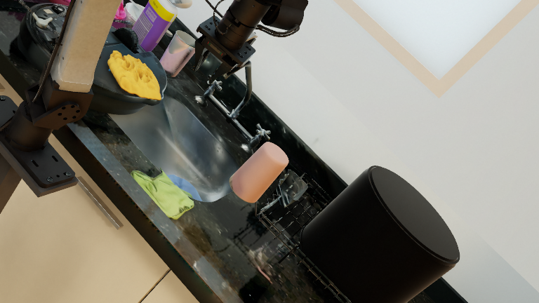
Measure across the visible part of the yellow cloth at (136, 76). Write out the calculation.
Physical span ≈ 12.5 cm
Edge pixels: (108, 65), (159, 86)
Span in the image = √((159 - 108)² + (86 - 65)²) = 55 px
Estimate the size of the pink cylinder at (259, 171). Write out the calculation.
Physical span ≈ 13.5 cm
Edge pixels: (237, 195), (281, 149)
Span in the image = √((281 - 237)² + (195 - 149)²) = 64 px
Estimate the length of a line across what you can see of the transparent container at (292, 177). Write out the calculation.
Physical span ≈ 6.7 cm
Edge pixels: (279, 181), (299, 198)
Span in the image = √((299 - 279)² + (198 - 181)²) = 26 px
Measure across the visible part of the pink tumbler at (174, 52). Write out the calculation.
Physical span ≈ 6.9 cm
Edge pixels: (166, 48), (188, 60)
Span in the image = √((188 - 166)² + (60 - 48)²) = 25 px
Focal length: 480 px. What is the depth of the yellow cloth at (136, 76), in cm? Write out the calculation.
Depth = focal length · physical span / span in the image = 480 · 12.5 / 55 = 109.1 cm
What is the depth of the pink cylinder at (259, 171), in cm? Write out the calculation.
Depth = focal length · physical span / span in the image = 480 · 13.5 / 64 = 101.2 cm
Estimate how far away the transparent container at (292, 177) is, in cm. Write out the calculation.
Depth = focal length · physical span / span in the image = 480 · 6.7 / 26 = 123.7 cm
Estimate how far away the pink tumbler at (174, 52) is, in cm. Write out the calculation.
Depth = focal length · physical span / span in the image = 480 · 6.9 / 25 = 132.5 cm
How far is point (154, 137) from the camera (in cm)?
139.1
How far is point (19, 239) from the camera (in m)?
1.102
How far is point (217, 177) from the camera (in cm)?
137.3
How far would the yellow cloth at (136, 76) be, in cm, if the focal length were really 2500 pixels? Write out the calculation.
Depth = focal length · physical span / span in the image = 2500 · 12.5 / 55 = 568.2 cm
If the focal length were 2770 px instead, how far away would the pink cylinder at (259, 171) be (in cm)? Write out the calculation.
Depth = focal length · physical span / span in the image = 2770 · 13.5 / 64 = 584.3 cm
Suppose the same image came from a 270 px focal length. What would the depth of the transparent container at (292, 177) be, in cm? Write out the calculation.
Depth = focal length · physical span / span in the image = 270 · 6.7 / 26 = 69.6 cm
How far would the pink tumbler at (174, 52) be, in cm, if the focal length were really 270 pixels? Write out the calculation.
Depth = focal length · physical span / span in the image = 270 · 6.9 / 25 = 74.5 cm
